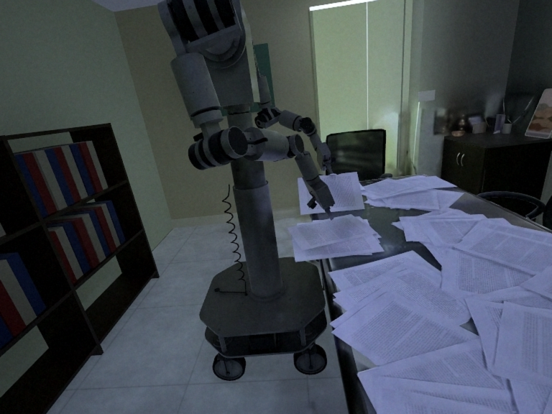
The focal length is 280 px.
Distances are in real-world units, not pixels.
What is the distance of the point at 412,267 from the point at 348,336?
13.27 inches

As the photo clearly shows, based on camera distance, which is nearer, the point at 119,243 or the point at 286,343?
the point at 286,343

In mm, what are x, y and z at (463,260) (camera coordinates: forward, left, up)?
(819, -556, -159)

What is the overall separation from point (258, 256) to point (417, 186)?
0.916 m

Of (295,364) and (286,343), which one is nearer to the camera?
(286,343)

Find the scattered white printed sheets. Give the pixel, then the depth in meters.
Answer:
[424,373], 0.508 meters

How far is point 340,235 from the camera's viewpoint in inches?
41.09

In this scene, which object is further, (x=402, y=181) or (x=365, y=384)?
(x=402, y=181)

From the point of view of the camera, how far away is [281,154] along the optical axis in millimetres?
787

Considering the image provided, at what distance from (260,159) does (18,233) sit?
121.9 centimetres

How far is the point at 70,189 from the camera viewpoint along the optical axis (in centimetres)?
155.5

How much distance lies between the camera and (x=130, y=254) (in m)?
2.262

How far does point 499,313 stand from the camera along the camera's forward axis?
618 millimetres

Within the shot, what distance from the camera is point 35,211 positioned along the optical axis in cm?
130.5

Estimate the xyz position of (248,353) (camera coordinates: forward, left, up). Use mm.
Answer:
(1191, 119, -631)

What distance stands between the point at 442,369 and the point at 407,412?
0.385ft

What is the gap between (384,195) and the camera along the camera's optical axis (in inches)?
54.64

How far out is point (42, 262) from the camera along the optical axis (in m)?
1.407

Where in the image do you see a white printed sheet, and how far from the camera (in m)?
[329,234], 1.060 m
